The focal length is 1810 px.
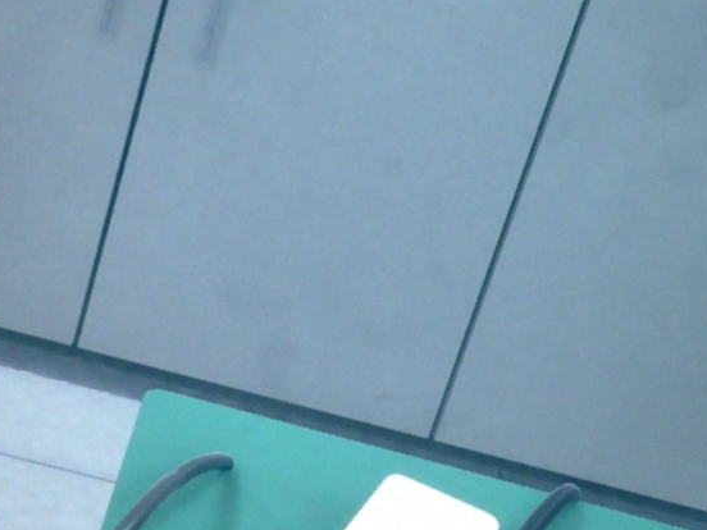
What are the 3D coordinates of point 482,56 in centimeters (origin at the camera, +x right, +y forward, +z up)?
(12.9, 181.1, 20.8)

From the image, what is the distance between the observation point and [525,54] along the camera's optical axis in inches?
71.27

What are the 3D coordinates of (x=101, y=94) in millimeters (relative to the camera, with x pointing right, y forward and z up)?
(-254, 1824, 173)

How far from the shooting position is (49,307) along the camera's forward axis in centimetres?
191.7

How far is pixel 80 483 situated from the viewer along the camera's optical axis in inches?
70.08

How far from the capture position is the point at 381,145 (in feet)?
6.06

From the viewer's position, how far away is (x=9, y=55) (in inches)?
71.18

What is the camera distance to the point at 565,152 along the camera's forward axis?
1.85m

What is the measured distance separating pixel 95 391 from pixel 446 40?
0.54 meters

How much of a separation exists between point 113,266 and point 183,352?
12.2 centimetres

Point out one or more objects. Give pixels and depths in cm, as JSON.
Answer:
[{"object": "dark grey cable", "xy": [190, 469], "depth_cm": 33.8}]

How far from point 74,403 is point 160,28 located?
41.1 cm

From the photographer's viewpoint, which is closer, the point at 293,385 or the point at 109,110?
the point at 109,110

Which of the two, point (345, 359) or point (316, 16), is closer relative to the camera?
point (316, 16)

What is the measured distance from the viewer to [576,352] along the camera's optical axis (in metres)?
1.94

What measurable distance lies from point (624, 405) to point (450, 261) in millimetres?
257

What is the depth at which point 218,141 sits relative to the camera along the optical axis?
72.62 inches
